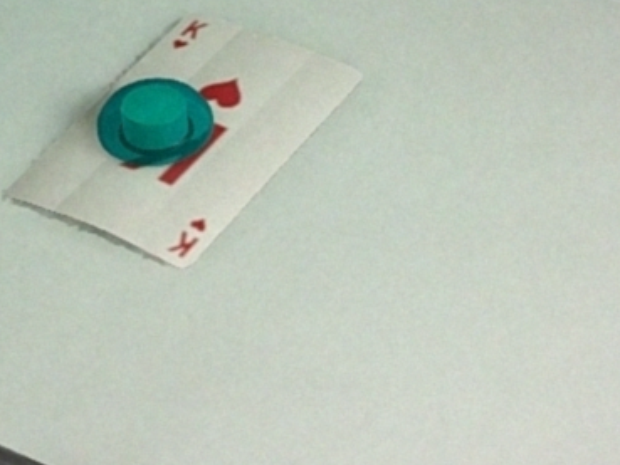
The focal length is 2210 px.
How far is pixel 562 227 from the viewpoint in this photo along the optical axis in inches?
21.42

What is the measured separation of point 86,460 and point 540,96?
0.166 metres

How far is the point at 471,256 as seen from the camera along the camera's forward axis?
0.538 metres

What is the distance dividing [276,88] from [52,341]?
0.335 feet

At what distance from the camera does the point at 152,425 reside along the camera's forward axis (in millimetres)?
501

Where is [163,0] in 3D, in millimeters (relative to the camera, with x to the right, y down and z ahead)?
(-41, -65, 619)

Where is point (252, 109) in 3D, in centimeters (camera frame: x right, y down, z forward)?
(-1.5, -3.2, 57.7)

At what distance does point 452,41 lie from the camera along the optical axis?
601 millimetres

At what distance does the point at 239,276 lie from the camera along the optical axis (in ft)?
1.759

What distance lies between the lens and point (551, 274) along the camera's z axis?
20.94 inches

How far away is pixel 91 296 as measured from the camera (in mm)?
533

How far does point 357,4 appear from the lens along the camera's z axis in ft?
2.017
